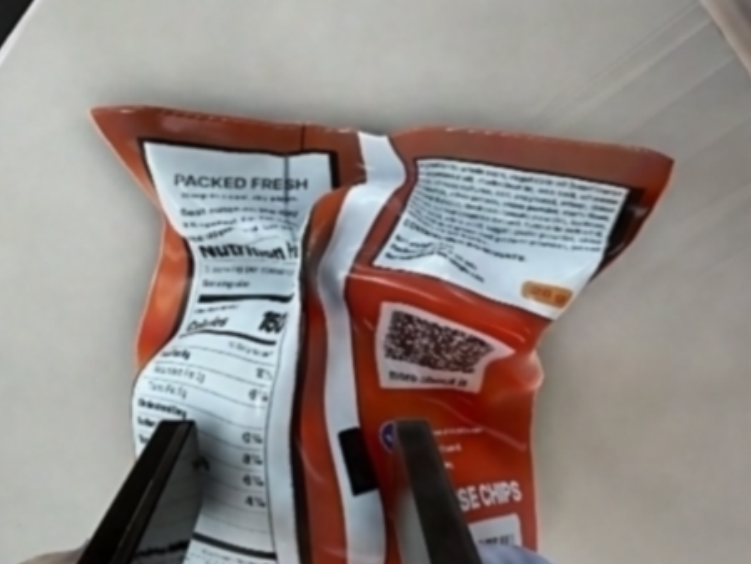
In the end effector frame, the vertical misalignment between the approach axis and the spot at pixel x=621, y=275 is 1 inch up.
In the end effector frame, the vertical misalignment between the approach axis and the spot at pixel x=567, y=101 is 3 inches up.
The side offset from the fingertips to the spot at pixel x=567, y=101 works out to 3 inches right.
